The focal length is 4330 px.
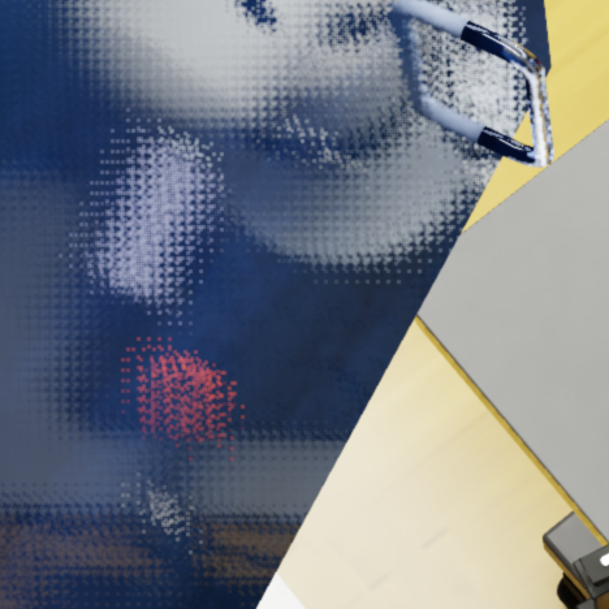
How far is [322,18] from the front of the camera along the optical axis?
130.2cm

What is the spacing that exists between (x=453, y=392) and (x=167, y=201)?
1871mm

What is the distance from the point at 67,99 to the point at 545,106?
424 mm

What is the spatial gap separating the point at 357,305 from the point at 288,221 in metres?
0.14

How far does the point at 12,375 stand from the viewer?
1172 millimetres

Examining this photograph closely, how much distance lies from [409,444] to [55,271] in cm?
193.2

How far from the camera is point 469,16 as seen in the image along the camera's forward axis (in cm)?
147.5

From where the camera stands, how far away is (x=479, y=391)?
2.27 meters

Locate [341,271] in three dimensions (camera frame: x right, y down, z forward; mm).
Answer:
(13, -11, 1468)

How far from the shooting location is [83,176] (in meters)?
1.15

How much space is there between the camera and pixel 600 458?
225.4cm

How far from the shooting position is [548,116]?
1518mm

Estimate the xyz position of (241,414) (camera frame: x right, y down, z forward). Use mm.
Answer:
(-21, 36, 1428)

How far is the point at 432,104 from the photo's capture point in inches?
58.41

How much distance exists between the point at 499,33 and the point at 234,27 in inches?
12.63

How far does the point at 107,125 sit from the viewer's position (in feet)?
3.78

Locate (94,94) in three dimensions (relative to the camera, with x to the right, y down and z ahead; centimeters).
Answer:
(-5.5, -5.5, 112.8)
